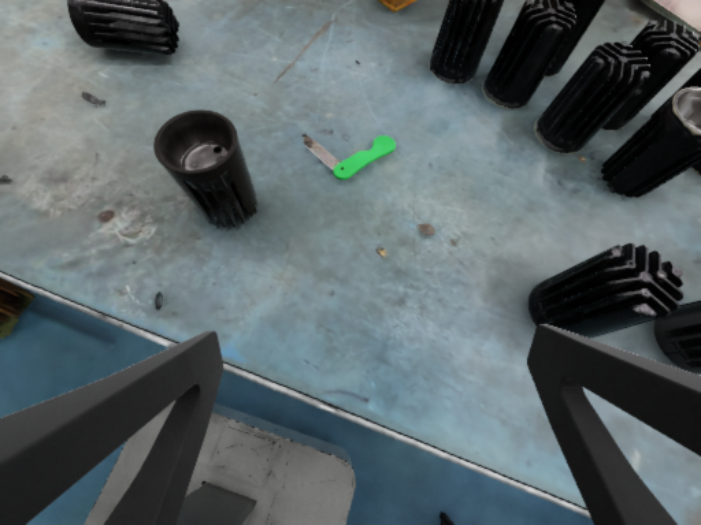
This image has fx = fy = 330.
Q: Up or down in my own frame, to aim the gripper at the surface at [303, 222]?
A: down
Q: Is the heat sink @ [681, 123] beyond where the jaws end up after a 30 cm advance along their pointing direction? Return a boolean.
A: false
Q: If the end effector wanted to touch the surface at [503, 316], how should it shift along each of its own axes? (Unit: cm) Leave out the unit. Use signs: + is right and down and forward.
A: [10.7, 8.0, 13.1]
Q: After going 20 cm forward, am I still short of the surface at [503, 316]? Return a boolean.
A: false
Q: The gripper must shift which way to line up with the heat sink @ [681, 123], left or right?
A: right
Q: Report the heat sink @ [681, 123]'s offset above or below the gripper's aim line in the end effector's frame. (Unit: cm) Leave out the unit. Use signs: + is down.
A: -5.1
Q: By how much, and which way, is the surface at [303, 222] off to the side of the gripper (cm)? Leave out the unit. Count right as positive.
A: -4.5
